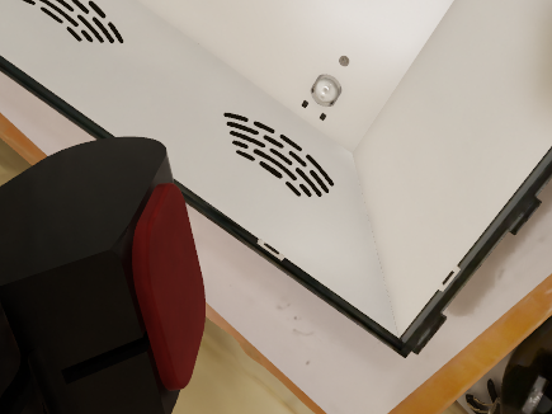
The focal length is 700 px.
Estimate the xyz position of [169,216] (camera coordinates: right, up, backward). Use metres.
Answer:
(-0.018, -0.002, -0.133)

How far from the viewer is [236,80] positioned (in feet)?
1.405

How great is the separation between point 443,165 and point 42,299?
29.4 cm

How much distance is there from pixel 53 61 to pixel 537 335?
0.489m

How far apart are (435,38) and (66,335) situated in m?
0.303

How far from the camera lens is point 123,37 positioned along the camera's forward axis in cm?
43.8

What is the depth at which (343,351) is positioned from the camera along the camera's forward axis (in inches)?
19.79

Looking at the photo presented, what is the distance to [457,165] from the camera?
369mm

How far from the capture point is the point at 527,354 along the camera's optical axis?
66.2 centimetres

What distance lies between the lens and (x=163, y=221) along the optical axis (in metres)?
0.129

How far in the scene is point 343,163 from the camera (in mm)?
418

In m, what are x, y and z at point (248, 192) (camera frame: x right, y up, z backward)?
(-0.013, 0.009, -0.421)

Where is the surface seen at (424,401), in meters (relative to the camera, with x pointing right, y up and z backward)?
(0.108, -0.140, -0.494)

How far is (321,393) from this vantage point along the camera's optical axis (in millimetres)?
521

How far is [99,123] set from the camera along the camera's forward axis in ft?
1.412

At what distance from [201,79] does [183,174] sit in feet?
0.191
